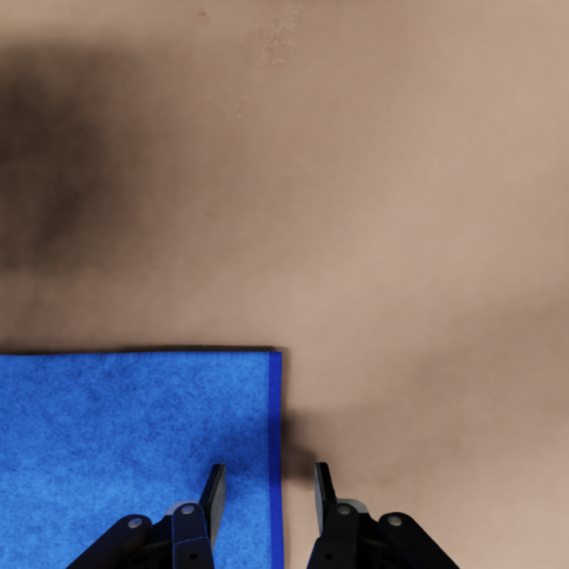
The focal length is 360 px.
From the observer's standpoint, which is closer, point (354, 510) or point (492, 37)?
point (354, 510)

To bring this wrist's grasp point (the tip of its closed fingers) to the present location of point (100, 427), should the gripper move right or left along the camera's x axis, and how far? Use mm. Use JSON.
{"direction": "left", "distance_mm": 86}

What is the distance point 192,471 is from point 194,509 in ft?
0.15

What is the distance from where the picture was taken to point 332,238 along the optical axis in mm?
189

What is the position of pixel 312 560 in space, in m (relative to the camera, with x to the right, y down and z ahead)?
(0.009, 0.085, 0.112)

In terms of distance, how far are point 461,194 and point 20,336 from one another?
0.24 metres

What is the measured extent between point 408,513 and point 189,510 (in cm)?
12.0

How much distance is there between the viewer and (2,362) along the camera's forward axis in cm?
18.1

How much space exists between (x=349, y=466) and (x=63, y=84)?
0.816ft

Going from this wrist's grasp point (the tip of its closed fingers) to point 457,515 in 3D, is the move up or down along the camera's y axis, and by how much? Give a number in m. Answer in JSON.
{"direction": "down", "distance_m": 0.022}

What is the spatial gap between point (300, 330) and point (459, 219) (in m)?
0.10

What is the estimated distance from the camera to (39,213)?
18.9cm

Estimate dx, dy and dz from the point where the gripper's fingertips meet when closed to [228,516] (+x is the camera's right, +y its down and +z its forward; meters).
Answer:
(-0.021, 0.019, -0.002)

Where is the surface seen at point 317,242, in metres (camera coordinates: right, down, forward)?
(0.017, -0.022, 0.189)

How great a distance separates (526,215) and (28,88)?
0.875 ft

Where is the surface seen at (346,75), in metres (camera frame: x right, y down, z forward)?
(0.032, -0.108, 0.187)

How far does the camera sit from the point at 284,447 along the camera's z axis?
192 mm

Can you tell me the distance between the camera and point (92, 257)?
0.19m

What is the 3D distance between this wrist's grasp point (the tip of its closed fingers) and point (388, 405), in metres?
0.07

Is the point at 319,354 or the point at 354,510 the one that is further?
the point at 319,354

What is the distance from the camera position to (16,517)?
18.7cm

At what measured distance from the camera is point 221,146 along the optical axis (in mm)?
188

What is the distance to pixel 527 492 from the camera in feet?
0.63

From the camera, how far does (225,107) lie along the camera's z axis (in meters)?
0.19

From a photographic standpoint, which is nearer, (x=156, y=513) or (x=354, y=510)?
(x=354, y=510)
